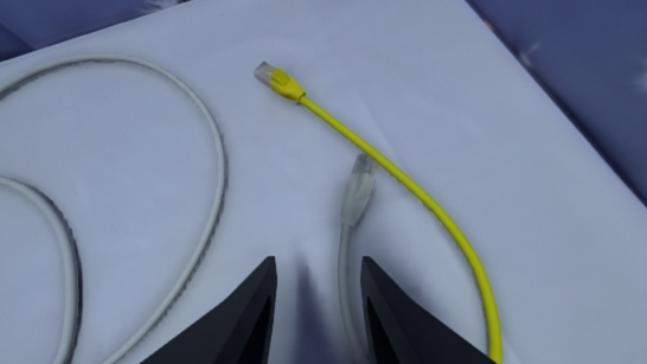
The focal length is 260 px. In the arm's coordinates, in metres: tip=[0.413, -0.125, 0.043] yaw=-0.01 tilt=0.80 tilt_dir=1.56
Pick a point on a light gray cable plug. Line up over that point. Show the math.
Light gray cable plug: pixel (354, 189)
Spot straight below the gripper: (318, 269)
Gap right in the picture ≈ 0.021 m
Gap up in the picture ≈ 0.042 m
Picture right, in the arm's axes = (cos(yaw), sin(yaw)) = (cos(-0.01), sin(-0.01)) = (1.000, -0.010)
Picture up, in the arm's axes = (-sin(yaw), cos(yaw)) = (0.010, 1.000)
Move = gap right * picture right + gap up * picture up = 0.021 * (1.000, -0.010) + 0.042 * (0.010, 1.000) = (0.021, 0.042) m
Target = tip + move = (0.413, -0.125) + (0.021, 0.042) = (0.434, -0.083) m
Distance to move = sqrt(0.021^2 + 0.042^2) = 0.047 m
Lined up to begin with (within 0.02 m)? 0.047 >= 0.02, so no
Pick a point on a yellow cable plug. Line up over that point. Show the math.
Yellow cable plug: pixel (276, 76)
Spot straight below the gripper: (318, 269)
Gap right in the picture ≈ -0.027 m
Gap up in the picture ≈ 0.121 m
Picture right, in the arm's axes = (cos(yaw), sin(yaw)) = (cos(-0.01), sin(-0.01)) = (1.000, -0.010)
Picture up, in the arm's axes = (-sin(yaw), cos(yaw)) = (0.010, 1.000)
Move = gap right * picture right + gap up * picture up = -0.027 * (1.000, -0.010) + 0.121 * (0.010, 1.000) = (-0.026, 0.121) m
Target = tip + move = (0.413, -0.125) + (-0.026, 0.121) = (0.387, -0.004) m
Distance to move = sqrt((-0.026)^2 + 0.121^2) = 0.124 m
Lined up to begin with (within 0.02 m)? 0.124 >= 0.02, so no
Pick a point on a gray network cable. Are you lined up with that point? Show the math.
Gray network cable: pixel (343, 299)
Spot straight below the gripper: (318, 269)
Gap right in the picture ≈ 0.012 m
Gap up in the picture ≈ -0.015 m
Picture right, in the arm's axes = (cos(yaw), sin(yaw)) = (cos(-0.01), sin(-0.01)) = (1.000, -0.010)
Picture up, in the arm's axes = (-sin(yaw), cos(yaw)) = (0.010, 1.000)
Move = gap right * picture right + gap up * picture up = 0.012 * (1.000, -0.010) + (-0.015) * (0.010, 1.000) = (0.012, -0.015) m
Target = tip + move = (0.413, -0.125) + (0.012, -0.015) = (0.425, -0.140) m
Distance to move = sqrt(0.012^2 + (-0.015)^2) = 0.019 m
Lined up (within 0.02 m)? 0.019 < 0.02, so yes
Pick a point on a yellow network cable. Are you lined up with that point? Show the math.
Yellow network cable: pixel (307, 103)
Spot straight below the gripper: (318, 269)
Gap right in the picture ≈ -0.007 m
Gap up in the picture ≈ 0.106 m
Picture right, in the arm's axes = (cos(yaw), sin(yaw)) = (cos(-0.01), sin(-0.01)) = (1.000, -0.010)
Picture up, in the arm's axes = (-sin(yaw), cos(yaw)) = (0.010, 1.000)
Move = gap right * picture right + gap up * picture up = -0.007 * (1.000, -0.010) + 0.106 * (0.010, 1.000) = (-0.006, 0.106) m
Target = tip + move = (0.413, -0.125) + (-0.006, 0.106) = (0.407, -0.019) m
Distance to move = sqrt((-0.006)^2 + 0.106^2) = 0.106 m
Lined up (within 0.02 m)? 0.106 >= 0.02, so no
